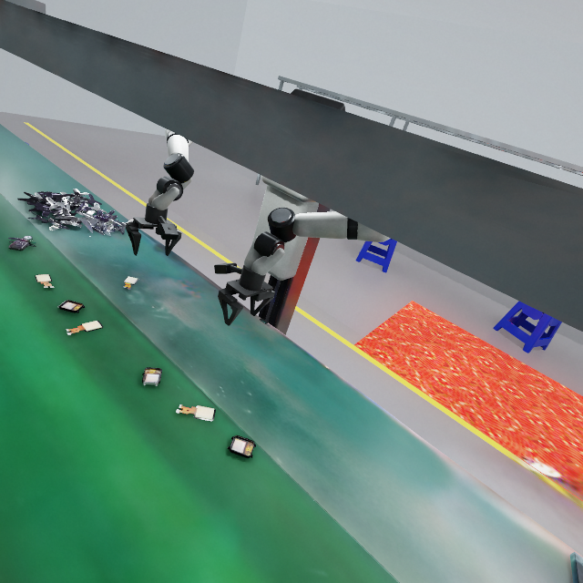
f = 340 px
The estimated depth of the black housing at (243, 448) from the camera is 67.0 centimetres.
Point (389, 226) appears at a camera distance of 63.7 centimetres.
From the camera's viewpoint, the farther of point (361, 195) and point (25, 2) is point (25, 2).
